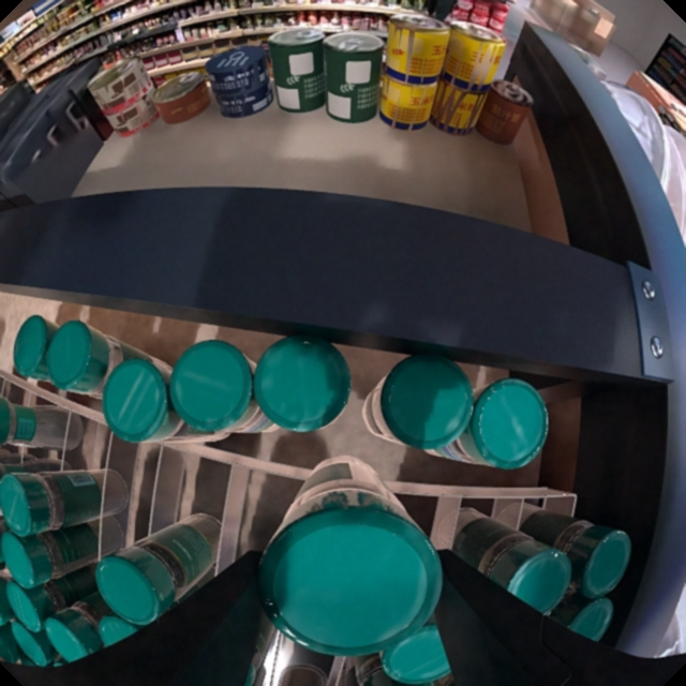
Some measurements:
Straight-line distance, point <135, 622> to the green topped spice jar located at <333, 597>, in centimeters? I get 14.1 cm.
Where along the depth axis is point <490, 376>, counting from the camera, in centimeters? Its depth is about 25.3 cm.
What's the depth to the green topped spice jar located at <333, 597>, in centimeters? Around 5.5 cm.
Checking: how far is point <296, 245> from my camera right now, in centimeters? 13.3 cm or so.
Depth reading at point <455, 136>, in centimeters? About 35.1 cm from the camera.
which one is more distant point <517, 233> or point <601, 194> Point <601, 194> is further away.
From this vantage point, how far off is point <259, 244>, in centimeters? Approximately 13.3 cm.
